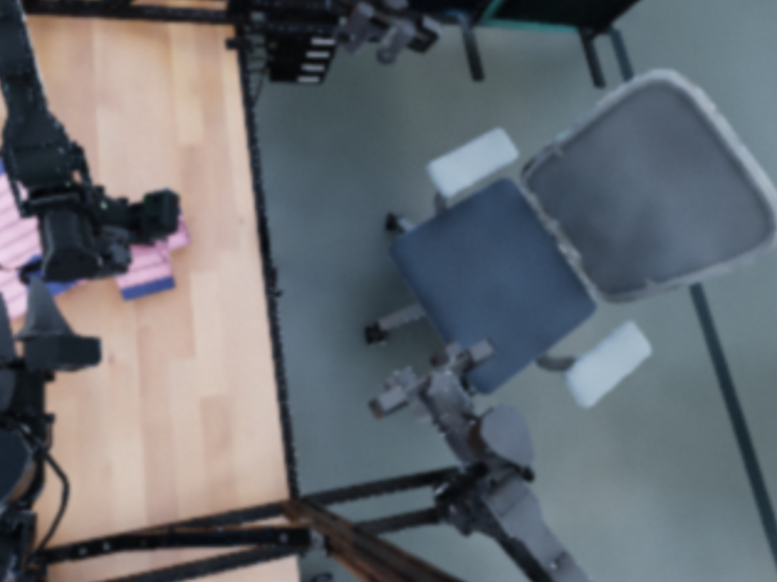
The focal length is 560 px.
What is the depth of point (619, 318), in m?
2.25
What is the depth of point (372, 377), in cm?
190.5
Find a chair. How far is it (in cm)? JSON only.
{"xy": [481, 273], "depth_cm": 159.2}
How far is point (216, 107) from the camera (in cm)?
101.8
